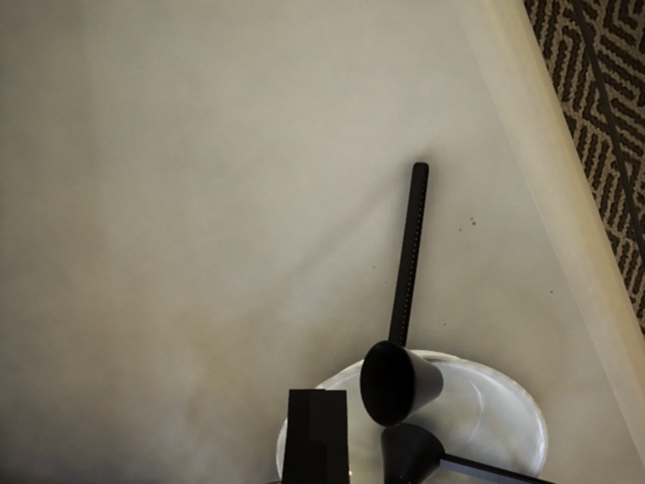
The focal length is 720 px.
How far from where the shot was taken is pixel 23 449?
40.2 cm

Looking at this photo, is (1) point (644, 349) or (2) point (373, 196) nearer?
(2) point (373, 196)

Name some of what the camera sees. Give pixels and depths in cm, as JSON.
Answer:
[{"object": "black measuring spoon", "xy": [404, 391], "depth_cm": 32.4}]

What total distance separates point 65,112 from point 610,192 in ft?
4.071

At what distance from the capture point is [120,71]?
28.4 cm

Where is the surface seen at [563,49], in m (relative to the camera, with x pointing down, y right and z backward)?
(-0.322, 0.405, -1.199)

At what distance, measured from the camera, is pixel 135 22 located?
27.3cm

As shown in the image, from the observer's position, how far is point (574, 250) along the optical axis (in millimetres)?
334

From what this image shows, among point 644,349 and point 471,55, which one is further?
point 644,349

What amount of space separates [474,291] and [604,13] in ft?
3.251

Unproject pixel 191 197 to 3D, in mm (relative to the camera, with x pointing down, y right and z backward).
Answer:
(-20, -58, -315)

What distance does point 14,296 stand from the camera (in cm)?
34.4

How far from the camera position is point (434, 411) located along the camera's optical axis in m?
0.385

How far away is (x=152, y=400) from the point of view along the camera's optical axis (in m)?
0.382

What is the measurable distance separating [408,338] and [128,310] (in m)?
0.140

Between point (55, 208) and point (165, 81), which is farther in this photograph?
point (55, 208)

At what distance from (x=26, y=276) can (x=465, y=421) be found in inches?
9.37

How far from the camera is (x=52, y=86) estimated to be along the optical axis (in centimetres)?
28.7
